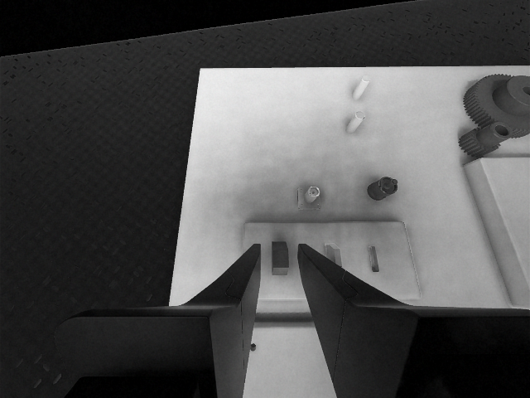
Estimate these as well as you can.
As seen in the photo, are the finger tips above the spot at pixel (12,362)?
yes
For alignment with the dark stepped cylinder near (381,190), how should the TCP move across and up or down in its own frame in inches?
right 3.0, up 1.2
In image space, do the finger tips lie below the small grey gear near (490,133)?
yes
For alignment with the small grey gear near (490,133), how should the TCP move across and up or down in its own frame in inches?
right 6.5, up 2.8
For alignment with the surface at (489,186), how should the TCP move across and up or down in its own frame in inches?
right 6.2, up 1.3
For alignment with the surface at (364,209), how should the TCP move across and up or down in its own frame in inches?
right 2.7, up 0.5
